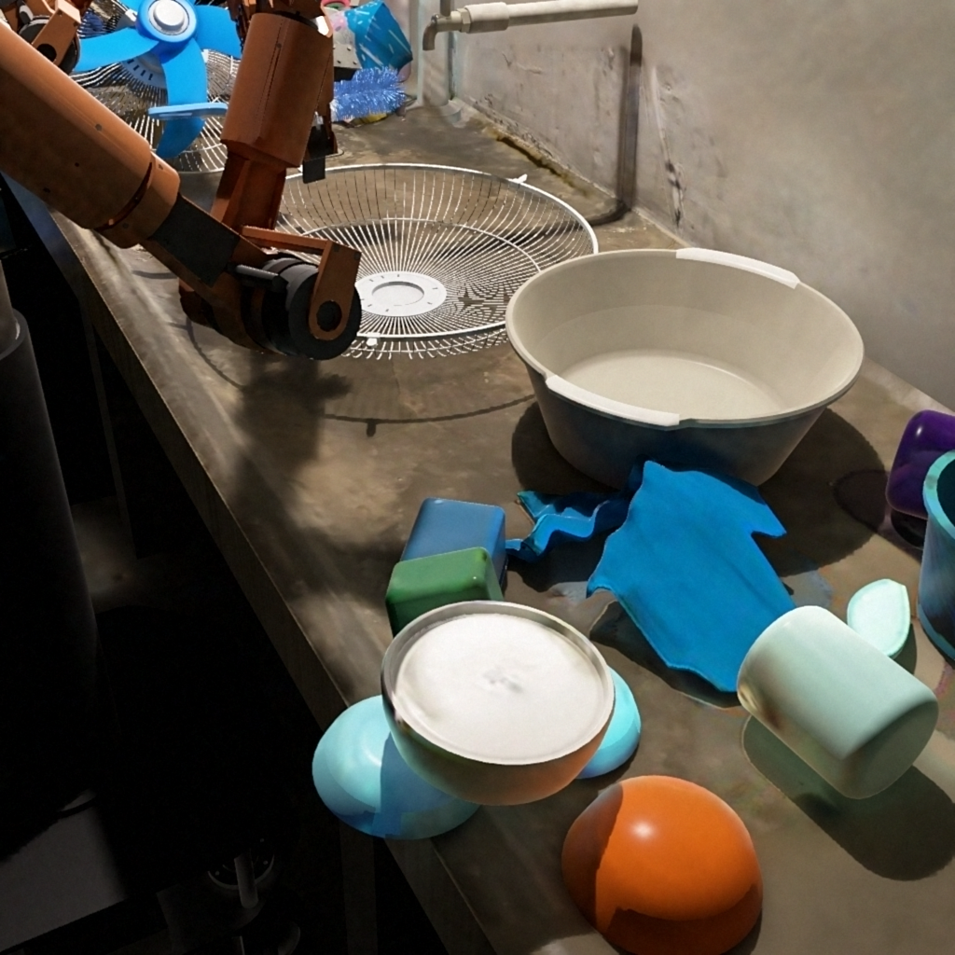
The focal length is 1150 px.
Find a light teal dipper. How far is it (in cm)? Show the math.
Pixel: (793, 676)
Opposite edges: (809, 606), (874, 794)
Apparent size = sqrt((874 - 809)^2 + (794 - 606)^2) = 199 px
Real size: about 12.2 cm
Depth = focal length * real size / apparent size = 1150 * 12.2 / 199 = 70.5 cm
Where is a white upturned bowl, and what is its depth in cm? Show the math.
Pixel: (458, 695)
Opposite edges: (384, 656), (599, 746)
Apparent size = sqrt((599 - 384)^2 + (746 - 656)^2) = 233 px
Real size: about 13.8 cm
Depth = focal length * real size / apparent size = 1150 * 13.8 / 233 = 68.1 cm
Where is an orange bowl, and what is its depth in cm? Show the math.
Pixel: (705, 870)
Opposite edges: (561, 865), (758, 865)
Apparent size = 758 - 561 = 197 px
Real size: about 11.4 cm
Depth = focal length * real size / apparent size = 1150 * 11.4 / 197 = 66.5 cm
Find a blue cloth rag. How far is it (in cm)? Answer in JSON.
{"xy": [688, 550], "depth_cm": 84.9}
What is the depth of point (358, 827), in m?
0.683
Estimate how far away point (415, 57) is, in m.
1.878
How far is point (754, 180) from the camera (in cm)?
124.5
